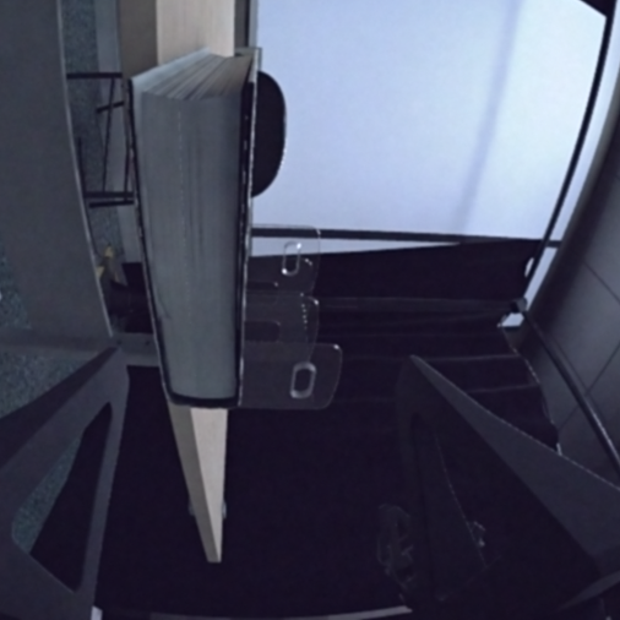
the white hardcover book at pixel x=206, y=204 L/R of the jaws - Left.
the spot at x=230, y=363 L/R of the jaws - Left.
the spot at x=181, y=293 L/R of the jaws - Left.
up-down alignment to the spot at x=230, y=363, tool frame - 5.5 cm down.
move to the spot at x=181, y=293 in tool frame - 3.3 cm left, then 1.6 cm down, then 5.8 cm forward.
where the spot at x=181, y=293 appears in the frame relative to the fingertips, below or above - Above.
